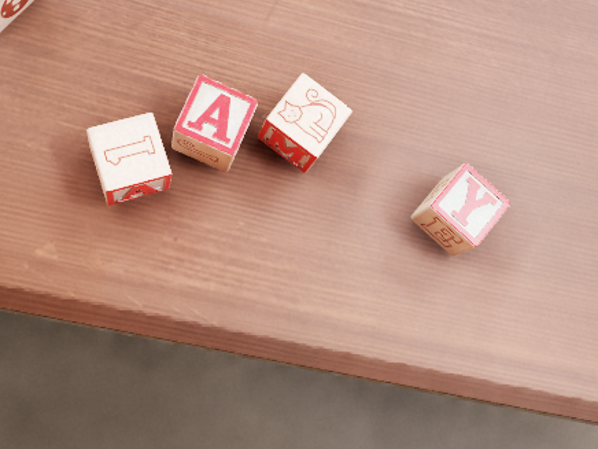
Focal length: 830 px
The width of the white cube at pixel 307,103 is 2.9 centimeters.
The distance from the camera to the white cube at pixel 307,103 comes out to 38.3 centimeters.
